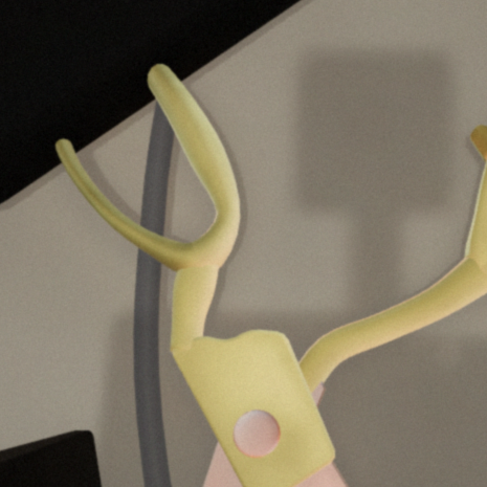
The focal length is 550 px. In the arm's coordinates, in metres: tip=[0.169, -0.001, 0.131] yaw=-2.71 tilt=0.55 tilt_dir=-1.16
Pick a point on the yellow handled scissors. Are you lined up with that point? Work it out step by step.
Yellow handled scissors: pixel (255, 379)
Spot straight below the gripper: (323, 457)
Error right in the picture: about -0.016 m
Error up in the picture: about 0.017 m
Picture right, in the arm's axes = (cos(yaw), sin(yaw)) = (cos(-2.71), sin(-2.71)) = (-0.908, -0.418)
Picture up, in the arm's axes = (-sin(yaw), cos(yaw)) = (0.418, -0.908)
Move = error right * picture right + error up * picture up = -0.016 * (-0.908, -0.418) + 0.017 * (0.418, -0.908) = (0.022, -0.009) m
Target = tip + move = (0.169, -0.001) + (0.022, -0.009) = (0.191, -0.010) m
Length of the move = sqrt(0.022^2 + (-0.009)^2) = 0.024 m
Lined up (within 0.02 m)? 0.024 >= 0.02, so no
